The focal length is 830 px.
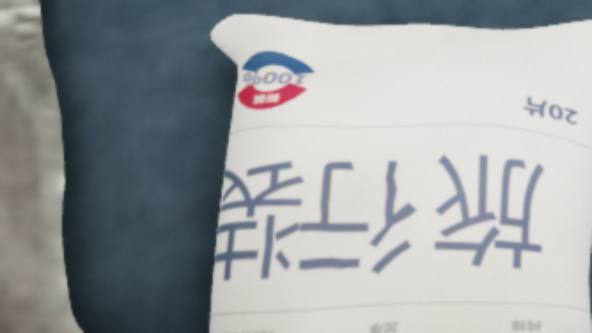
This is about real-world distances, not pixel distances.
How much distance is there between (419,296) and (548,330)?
0.029 m

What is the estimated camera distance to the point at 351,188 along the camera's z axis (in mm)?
187

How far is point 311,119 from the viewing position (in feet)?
0.637

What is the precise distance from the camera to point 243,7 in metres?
0.253

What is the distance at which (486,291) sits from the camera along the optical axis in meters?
0.175

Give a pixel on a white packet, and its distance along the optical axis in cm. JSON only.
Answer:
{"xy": [474, 294], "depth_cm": 17.5}

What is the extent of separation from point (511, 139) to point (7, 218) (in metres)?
0.128

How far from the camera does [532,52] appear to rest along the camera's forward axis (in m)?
0.203

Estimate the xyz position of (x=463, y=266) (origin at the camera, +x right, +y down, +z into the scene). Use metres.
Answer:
(0.036, 0.022, 0.178)

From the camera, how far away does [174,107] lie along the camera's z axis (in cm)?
24.5

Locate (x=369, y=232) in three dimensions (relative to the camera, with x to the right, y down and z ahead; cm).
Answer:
(1.7, 1.5, 18.4)

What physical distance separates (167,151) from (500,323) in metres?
0.111

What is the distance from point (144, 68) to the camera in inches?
9.84

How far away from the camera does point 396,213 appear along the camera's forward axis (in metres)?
0.184
